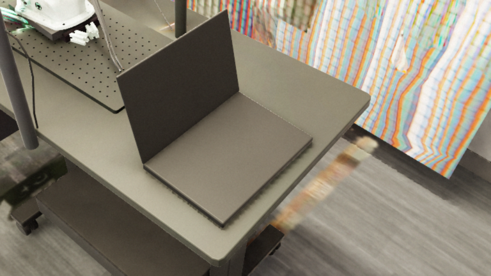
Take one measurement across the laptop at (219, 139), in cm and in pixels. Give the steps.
Actual size ≈ 37.8 cm
Edge pixels: (159, 49), (256, 195)
Size in pixels = √((256 − 159)² + (195 − 49)²) = 175 px
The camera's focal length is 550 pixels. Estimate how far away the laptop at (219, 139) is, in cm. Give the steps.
Depth = focal length × actual size ÷ size in pixels = 550 × 37.8 ÷ 175 = 118.8 cm
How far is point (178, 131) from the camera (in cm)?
128.7
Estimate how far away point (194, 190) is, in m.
1.196
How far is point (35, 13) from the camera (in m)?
1.501
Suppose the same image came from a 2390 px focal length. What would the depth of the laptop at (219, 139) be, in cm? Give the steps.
Depth = focal length × actual size ÷ size in pixels = 2390 × 37.8 ÷ 175 = 516.2 cm
